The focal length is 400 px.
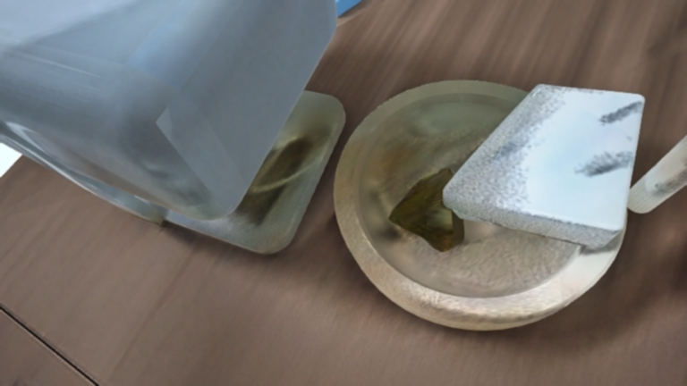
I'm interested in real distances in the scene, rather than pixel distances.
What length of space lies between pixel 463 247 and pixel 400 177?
2.52 inches

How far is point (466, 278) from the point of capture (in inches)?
9.23

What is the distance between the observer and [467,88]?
11.53 inches

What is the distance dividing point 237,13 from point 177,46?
31mm

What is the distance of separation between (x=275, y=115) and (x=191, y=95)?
7.2 cm

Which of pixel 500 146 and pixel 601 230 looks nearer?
pixel 601 230

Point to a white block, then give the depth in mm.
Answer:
(564, 136), 226 mm

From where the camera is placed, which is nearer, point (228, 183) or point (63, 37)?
point (63, 37)

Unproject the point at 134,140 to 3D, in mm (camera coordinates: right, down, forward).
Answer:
(-79, -20, 152)

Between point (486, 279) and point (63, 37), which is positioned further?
point (486, 279)

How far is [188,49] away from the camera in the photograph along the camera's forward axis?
15.9 cm

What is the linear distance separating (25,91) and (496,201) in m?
0.221

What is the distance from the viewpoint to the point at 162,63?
0.155 m

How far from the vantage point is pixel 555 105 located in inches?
9.27

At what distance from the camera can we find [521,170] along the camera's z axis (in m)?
0.221

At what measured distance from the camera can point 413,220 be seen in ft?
0.775

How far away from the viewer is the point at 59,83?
0.507ft

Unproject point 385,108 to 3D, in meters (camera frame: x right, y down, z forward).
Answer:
(0.032, -0.063, 0.298)
